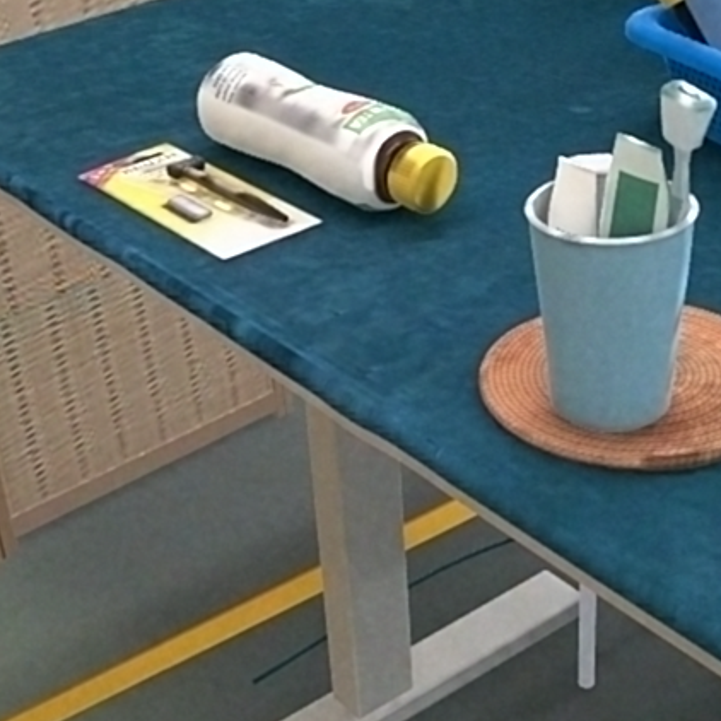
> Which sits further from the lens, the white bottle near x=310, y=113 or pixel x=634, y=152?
The white bottle near x=310, y=113 lies farther out.
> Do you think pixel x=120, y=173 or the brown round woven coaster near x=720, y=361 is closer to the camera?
The closer one is the brown round woven coaster near x=720, y=361.
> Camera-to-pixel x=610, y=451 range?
About 0.747 meters.
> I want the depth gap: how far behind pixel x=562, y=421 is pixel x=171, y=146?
It's 0.349 meters farther away.
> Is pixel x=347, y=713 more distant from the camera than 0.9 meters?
yes
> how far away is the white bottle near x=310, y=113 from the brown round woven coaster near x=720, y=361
Straight line: 0.335 meters.
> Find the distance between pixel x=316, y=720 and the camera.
I'd say 1.714 meters.
